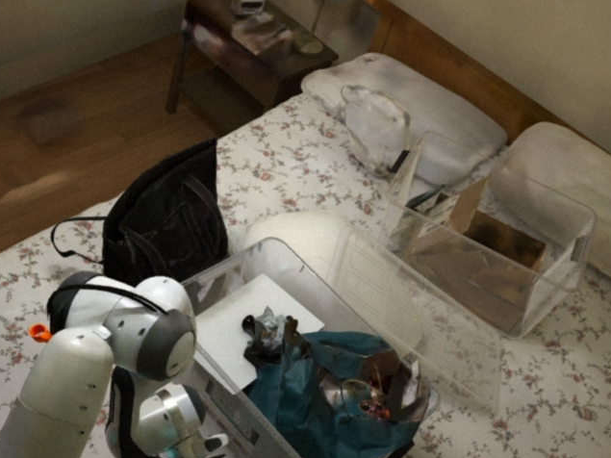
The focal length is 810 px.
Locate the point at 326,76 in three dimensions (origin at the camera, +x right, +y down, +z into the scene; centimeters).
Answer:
(7.2, -52.3, 276.7)

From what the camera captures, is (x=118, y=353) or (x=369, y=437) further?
(x=369, y=437)

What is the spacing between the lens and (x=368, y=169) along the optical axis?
8.345ft

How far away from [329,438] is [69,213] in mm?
1890

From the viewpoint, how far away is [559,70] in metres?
2.81

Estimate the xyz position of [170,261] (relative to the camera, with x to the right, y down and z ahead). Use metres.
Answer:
(-0.318, 0.076, 1.899)

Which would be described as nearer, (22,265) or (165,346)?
(165,346)

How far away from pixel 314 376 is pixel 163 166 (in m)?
0.66

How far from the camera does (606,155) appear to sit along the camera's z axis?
258.7 cm

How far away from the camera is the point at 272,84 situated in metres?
3.12

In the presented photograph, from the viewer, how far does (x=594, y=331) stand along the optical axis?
7.587ft

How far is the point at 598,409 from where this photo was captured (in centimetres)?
209.7

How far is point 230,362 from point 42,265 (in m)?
0.55

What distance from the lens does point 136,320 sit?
1.11 meters

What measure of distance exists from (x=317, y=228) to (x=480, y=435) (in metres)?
0.64

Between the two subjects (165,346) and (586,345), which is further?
(586,345)

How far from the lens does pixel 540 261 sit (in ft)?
7.64
